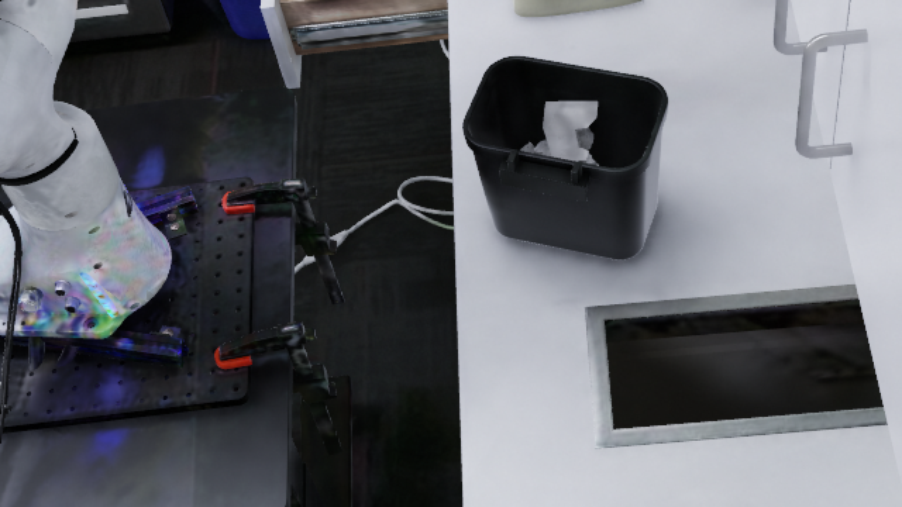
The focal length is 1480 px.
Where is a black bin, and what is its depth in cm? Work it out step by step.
Position in the image: (594, 224)
Edges: (465, 140), (659, 173)
Apparent span = √((659 − 465)² + (173 − 140)²) = 197 px
Real span ≈ 20.2 cm
Depth = focal length × real span ÷ apparent span = 1480 × 20.2 ÷ 197 = 151.8 cm
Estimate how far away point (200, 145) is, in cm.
179.7
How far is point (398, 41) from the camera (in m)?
2.027
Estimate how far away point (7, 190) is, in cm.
146.3
